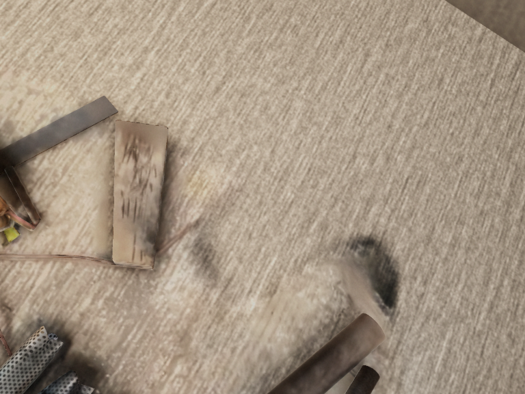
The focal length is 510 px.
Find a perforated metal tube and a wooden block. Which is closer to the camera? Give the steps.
Perforated metal tube: pixel (16, 371), depth ≈ 56.6 cm
Wooden block: pixel (141, 186), depth ≈ 66.6 cm
Depths: 56.6 < 66.6
Closer: perforated metal tube
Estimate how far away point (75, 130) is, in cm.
70.4
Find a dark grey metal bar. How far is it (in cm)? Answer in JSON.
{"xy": [74, 124], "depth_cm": 70.7}
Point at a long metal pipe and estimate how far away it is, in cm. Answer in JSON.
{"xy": [305, 377], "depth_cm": 61.3}
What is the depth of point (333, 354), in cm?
62.7
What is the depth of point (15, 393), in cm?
56.5
